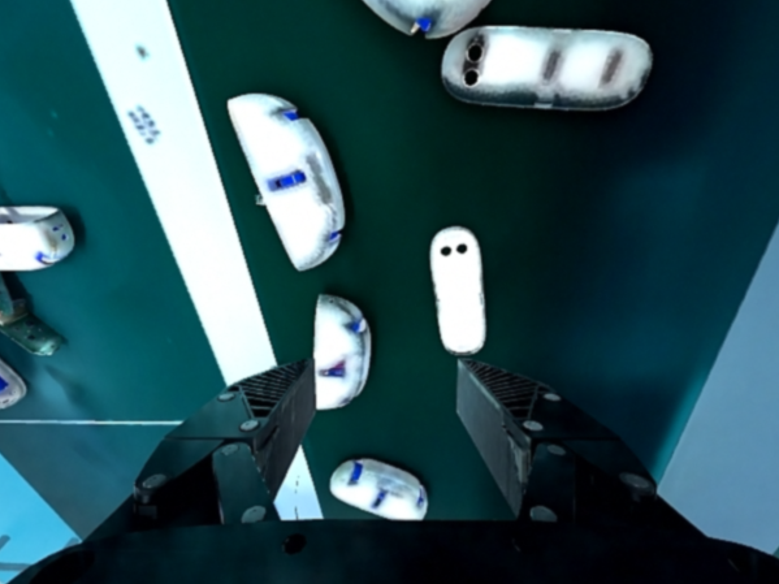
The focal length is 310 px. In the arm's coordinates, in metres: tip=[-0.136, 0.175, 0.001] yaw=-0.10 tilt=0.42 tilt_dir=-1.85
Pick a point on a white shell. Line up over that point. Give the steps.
White shell: at (347, 329)
Spot straight below the gripper: (391, 305)
Offset right in the image ≈ -0.028 m
Offset up in the image ≈ -0.006 m
Image right, in the arm's axes = (cos(yaw), sin(yaw)) = (cos(-0.10), sin(-0.10)) = (0.995, -0.100)
Image up, in the arm's axes = (-sin(yaw), cos(yaw)) = (0.100, 0.995)
Move = offset right × image right + offset up × image up = -0.028 × (0.995, -0.100) + (-0.006) × (0.100, 0.995) = (-0.028, -0.003) m
New position = tip + move = (-0.136, 0.175) + (-0.028, -0.003) = (-0.164, 0.172) m
Distance to move = √((-0.028)² + (-0.003)²) = 0.028 m
Lined up already (within 0.02 m)? 0.028 ≥ 0.02, so no
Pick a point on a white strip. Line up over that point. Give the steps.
White strip: at (182, 182)
Spot straight below the gripper: (391, 305)
Offset right in the image ≈ -0.135 m
Offset up in the image ≈ 0.083 m
Image right, in the arm's axes = (cos(yaw), sin(yaw)) = (cos(-0.10), sin(-0.10)) = (0.995, -0.100)
Image up, in the arm's axes = (-sin(yaw), cos(yaw)) = (0.100, 0.995)
Move = offset right × image right + offset up × image up = -0.135 × (0.995, -0.100) + 0.083 × (0.100, 0.995) = (-0.126, 0.096) m
New position = tip + move = (-0.136, 0.175) + (-0.126, 0.096) = (-0.262, 0.271) m
Distance to move = √((-0.126)² + 0.096²) = 0.158 m
Lined up already (within 0.02 m)? 0.158 ≥ 0.02, so no
